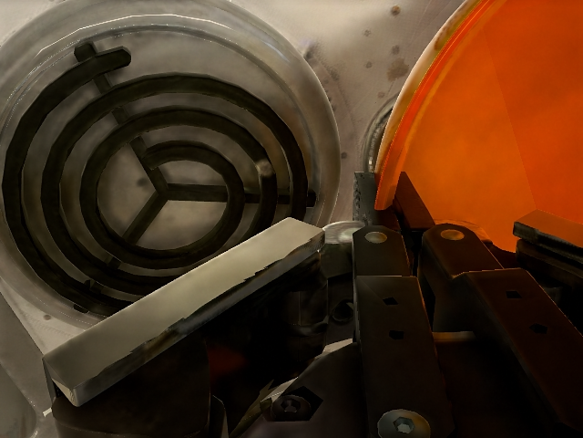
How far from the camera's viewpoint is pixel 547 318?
0.09 metres

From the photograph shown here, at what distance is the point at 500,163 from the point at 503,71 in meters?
0.03

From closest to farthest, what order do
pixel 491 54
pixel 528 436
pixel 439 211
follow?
pixel 528 436
pixel 491 54
pixel 439 211

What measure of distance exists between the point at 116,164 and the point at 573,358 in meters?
0.16

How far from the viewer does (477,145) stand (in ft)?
0.63

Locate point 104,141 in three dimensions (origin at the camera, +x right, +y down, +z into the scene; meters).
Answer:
(-0.060, -0.025, 0.192)

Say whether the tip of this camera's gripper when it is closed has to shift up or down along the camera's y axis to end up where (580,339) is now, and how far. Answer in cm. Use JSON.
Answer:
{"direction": "down", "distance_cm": 2.3}

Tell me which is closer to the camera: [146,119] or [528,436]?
[528,436]

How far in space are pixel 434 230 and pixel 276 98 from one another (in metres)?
0.10

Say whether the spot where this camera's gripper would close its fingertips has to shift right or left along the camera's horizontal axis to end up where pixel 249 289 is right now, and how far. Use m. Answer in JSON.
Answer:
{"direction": "left", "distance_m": 0.033}

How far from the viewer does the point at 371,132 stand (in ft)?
0.76

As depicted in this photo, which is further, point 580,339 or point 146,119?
point 146,119

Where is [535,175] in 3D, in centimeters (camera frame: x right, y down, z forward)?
(8.3, -1.5, 20.4)

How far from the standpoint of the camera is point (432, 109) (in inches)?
7.22

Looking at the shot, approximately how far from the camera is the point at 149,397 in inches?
3.47

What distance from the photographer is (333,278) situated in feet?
0.41

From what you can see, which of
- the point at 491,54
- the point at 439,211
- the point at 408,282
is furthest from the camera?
the point at 439,211

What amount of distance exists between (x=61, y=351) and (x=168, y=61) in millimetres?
131

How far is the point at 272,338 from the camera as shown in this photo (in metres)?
0.13

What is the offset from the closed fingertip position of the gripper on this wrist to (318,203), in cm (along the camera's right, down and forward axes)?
(-1.5, -0.1, 5.7)

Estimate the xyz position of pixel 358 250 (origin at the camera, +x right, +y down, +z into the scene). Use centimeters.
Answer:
(1.4, 0.6, 12.1)

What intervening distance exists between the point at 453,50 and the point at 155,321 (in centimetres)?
8.6

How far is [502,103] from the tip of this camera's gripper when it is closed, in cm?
5.4

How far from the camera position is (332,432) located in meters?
0.08

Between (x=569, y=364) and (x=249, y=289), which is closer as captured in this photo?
(x=569, y=364)

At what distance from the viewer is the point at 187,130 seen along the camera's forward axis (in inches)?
8.21

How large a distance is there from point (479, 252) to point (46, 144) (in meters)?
0.15
